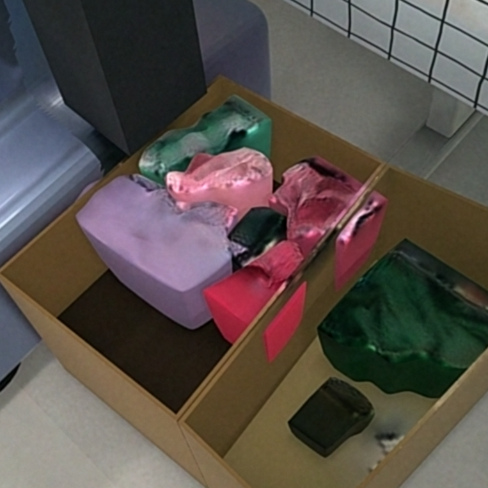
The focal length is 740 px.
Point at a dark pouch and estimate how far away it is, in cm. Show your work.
Position in the image: (320, 421)
Opposite edges: (305, 444), (359, 390)
Apparent size = sqrt((359 - 305)**2 + (444 - 390)**2) = 76 px
Physical size ~ 9.7 cm
Distance = focal length * physical size / apparent size = 740 * 9.7 / 76 = 94.4 cm
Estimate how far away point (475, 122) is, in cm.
130.7
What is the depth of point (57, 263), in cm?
99.1
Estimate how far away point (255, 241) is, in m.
0.90
